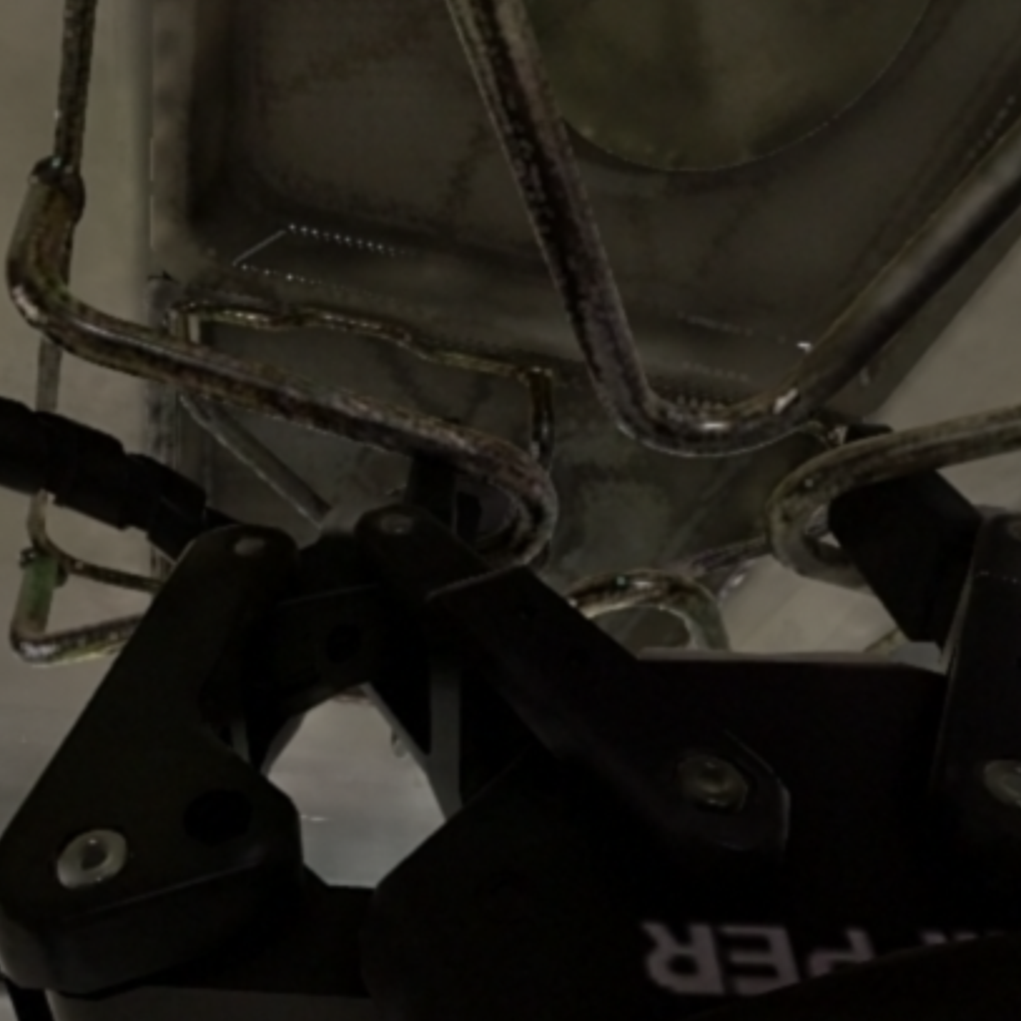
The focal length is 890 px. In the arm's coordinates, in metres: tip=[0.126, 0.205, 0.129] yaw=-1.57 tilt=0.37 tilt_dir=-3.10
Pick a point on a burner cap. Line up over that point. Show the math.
Burner cap: pixel (681, 21)
Spot straight below the gripper: (588, 172)
Error right in the image ≈ 0.011 m
Error up in the image ≈ 0.052 m
Image right, in the arm's axes = (cos(yaw), sin(yaw)) = (cos(-1.57), sin(-1.57)) = (0.001, -1.000)
Image up, in the arm's axes = (-sin(yaw), cos(yaw)) = (1.000, 0.001)
Move = error right × image right + error up × image up = 0.011 × (0.001, -1.000) + 0.052 × (1.000, 0.001) = (0.052, -0.011) m
New position = tip + move = (0.126, 0.205) + (0.052, -0.011) = (0.178, 0.194) m
Distance to move = √(0.052² + (-0.011)²) = 0.053 m
Lined up to begin with (within 0.02 m)? 0.053 ≥ 0.02, so no
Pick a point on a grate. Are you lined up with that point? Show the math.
Grate: pixel (543, 440)
Spot straight below the gripper: (588, 172)
Error right in the image ≈ -0.011 m
Error up in the image ≈ -0.056 m
Image right, in the arm's axes = (cos(yaw), sin(yaw)) = (cos(-1.57), sin(-1.57)) = (0.001, -1.000)
Image up, in the arm's axes = (-sin(yaw), cos(yaw)) = (1.000, 0.001)
Move = error right × image right + error up × image up = -0.011 × (0.001, -1.000) + (-0.056) × (1.000, 0.001) = (-0.056, 0.011) m
New position = tip + move = (0.126, 0.205) + (-0.056, 0.011) = (0.070, 0.216) m
Distance to move = √((-0.056)² + 0.011²) = 0.057 m
Lined up (within 0.02 m)? 0.057 ≥ 0.02, so no
